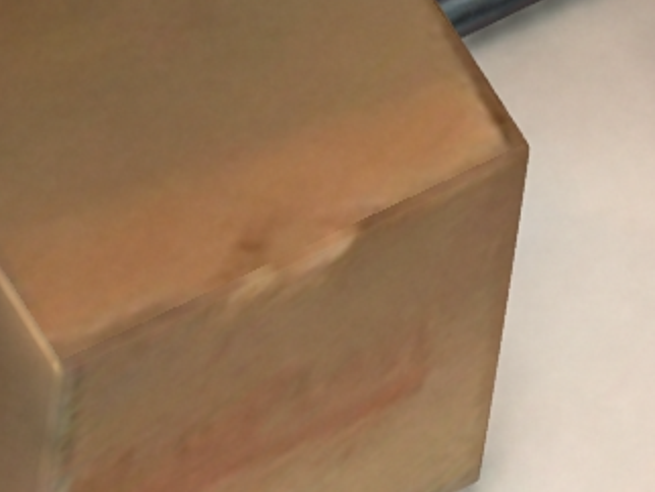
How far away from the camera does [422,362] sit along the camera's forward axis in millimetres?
1111

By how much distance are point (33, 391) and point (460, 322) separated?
0.441 ft

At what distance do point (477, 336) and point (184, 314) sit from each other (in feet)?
0.382

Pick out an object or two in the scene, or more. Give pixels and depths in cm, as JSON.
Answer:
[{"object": "small cardboard box", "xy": [257, 373], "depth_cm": 106.4}]

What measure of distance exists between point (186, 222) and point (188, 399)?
1.65 inches

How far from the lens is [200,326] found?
3.391 feet

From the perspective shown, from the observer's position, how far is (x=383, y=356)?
43.20 inches

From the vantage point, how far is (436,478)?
1.149 m

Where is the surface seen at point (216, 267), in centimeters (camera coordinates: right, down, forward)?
(-2.5, 0.5, 103.5)

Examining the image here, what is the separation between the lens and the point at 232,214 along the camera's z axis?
1.046 metres

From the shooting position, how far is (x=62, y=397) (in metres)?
1.013

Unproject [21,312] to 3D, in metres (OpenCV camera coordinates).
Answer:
(-0.068, 0.015, 1.012)

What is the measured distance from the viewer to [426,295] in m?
1.093

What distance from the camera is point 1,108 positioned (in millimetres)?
1044
